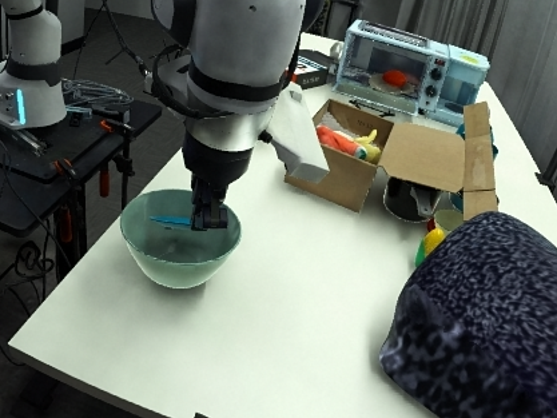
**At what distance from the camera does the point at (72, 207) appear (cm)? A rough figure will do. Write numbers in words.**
Ninety-one centimetres

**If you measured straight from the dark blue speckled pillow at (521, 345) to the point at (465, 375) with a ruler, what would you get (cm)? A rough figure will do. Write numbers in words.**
Seven centimetres

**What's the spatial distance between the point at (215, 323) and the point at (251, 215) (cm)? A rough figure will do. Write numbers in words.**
Twenty-six centimetres

